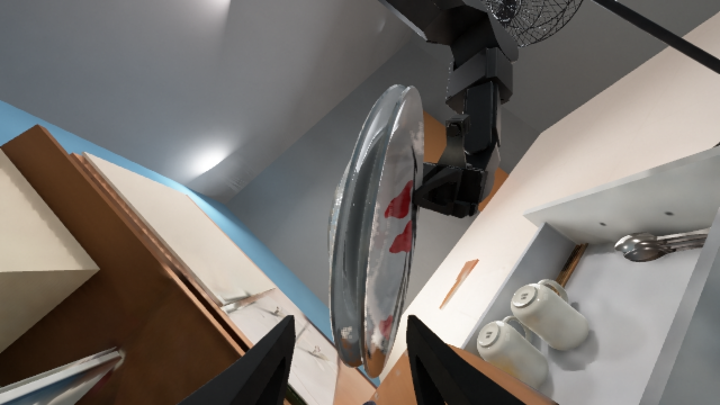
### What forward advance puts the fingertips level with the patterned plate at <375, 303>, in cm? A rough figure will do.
9 cm

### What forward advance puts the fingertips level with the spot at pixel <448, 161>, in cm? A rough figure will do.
26 cm

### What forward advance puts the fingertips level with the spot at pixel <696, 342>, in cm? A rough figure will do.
8 cm

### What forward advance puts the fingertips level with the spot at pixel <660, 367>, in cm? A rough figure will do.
7 cm

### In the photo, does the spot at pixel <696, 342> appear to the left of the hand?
no

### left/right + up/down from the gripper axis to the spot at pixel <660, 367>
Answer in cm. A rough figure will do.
30 cm right / 13 cm down

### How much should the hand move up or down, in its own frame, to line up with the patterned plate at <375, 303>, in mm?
68 mm down

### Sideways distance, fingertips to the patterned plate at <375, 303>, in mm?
21 mm right

